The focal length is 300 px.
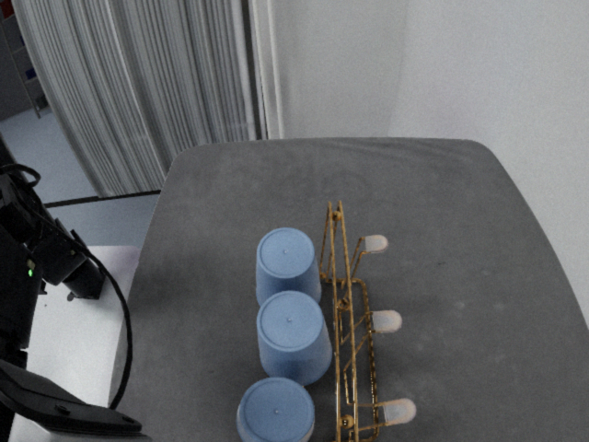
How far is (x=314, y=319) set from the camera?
0.243 m

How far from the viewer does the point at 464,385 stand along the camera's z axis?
1.027 feet

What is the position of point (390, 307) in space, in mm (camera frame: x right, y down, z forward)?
(137, 122, 399)

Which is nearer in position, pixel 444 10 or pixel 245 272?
pixel 245 272

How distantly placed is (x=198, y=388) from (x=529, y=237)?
0.627m

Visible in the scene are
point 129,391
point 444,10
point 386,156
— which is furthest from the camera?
point 444,10

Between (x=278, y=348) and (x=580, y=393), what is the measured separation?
493 mm

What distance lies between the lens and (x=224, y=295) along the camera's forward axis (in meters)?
0.419

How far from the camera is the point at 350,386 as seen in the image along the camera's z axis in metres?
0.330

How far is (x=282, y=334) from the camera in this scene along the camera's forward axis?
235 millimetres

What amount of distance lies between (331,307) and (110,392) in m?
0.342

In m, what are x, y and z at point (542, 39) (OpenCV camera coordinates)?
(0.501, -0.367, 0.376)

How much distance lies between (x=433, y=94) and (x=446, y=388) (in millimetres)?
952

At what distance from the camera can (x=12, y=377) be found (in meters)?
0.060

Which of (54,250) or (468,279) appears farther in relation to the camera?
(468,279)

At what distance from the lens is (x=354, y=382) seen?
0.181 metres

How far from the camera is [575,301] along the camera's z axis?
0.360 meters
